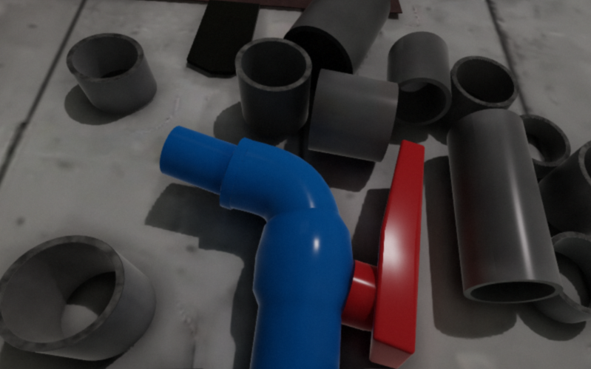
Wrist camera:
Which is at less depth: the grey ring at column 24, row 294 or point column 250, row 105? The grey ring at column 24, row 294 is closer.
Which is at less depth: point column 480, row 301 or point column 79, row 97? Point column 480, row 301 is closer.
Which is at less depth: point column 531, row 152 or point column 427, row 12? Point column 531, row 152 is closer.
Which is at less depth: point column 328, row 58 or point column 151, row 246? Point column 151, row 246 is closer.
